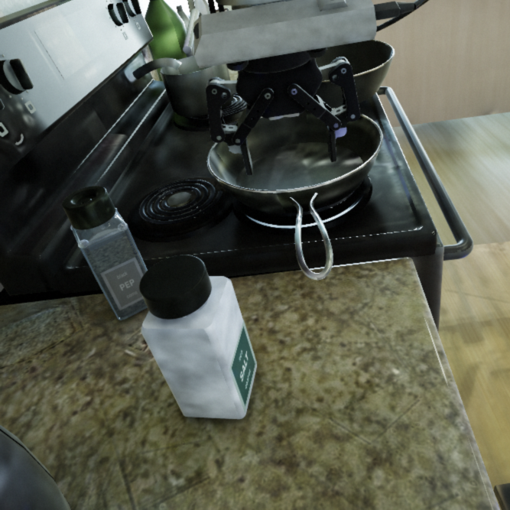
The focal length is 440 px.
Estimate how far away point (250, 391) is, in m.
0.459
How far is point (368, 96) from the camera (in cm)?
95.5
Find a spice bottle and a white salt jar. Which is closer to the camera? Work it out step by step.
Spice bottle: pixel (106, 256), depth ~ 52.7 cm
White salt jar: pixel (222, 353), depth ~ 38.6 cm
Comparison: 38.6 < 52.7
Closer to the camera: white salt jar
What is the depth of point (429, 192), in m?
2.289
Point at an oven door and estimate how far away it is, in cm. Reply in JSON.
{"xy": [432, 271], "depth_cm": 62.8}
